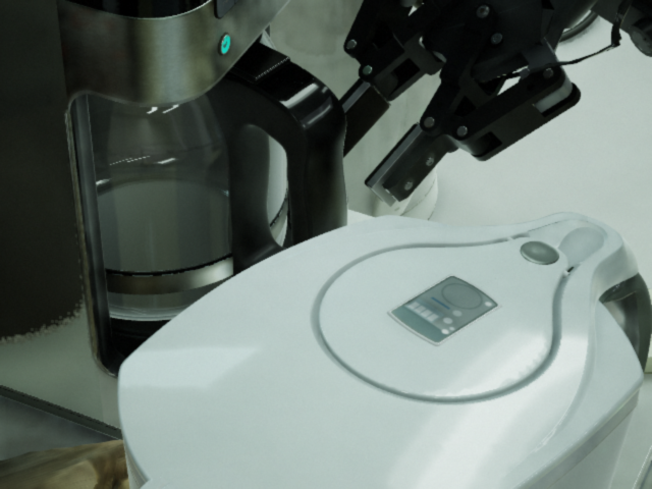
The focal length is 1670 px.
<question>Between point (634, 33) and point (345, 460), how far is it?
(1) 406 millimetres
(2) 888 millimetres</question>
<answer>1</answer>
<question>I'm trying to figure out how much farther back point (365, 222) is than point (304, 438). Any idea?
(1) 29 millimetres
(2) 54 millimetres
(3) 101 millimetres</question>
<answer>3</answer>
<question>Depth to point (91, 76), please.
(1) 374 millimetres
(2) 1433 millimetres
(3) 732 millimetres
(4) 191 millimetres</question>
<answer>3</answer>
